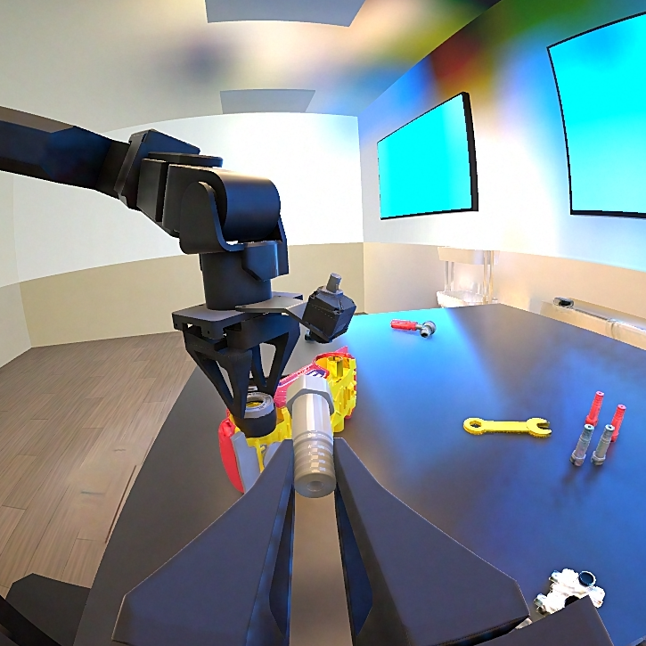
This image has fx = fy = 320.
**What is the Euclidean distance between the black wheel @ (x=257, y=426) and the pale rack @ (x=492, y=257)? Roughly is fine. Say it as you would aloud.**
sixty-nine inches

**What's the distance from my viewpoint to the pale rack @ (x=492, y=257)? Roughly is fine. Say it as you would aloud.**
sixty-four inches

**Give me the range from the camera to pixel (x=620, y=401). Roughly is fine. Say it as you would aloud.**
fifteen inches

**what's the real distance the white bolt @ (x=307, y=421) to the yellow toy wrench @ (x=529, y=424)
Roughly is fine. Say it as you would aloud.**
sixteen inches

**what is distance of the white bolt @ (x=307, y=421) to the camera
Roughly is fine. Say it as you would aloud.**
four inches

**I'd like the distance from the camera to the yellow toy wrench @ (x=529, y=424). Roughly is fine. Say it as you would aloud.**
fifteen inches

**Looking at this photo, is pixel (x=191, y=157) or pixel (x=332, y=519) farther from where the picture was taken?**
pixel (x=332, y=519)

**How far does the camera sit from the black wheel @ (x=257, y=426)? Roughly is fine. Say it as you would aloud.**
eleven inches

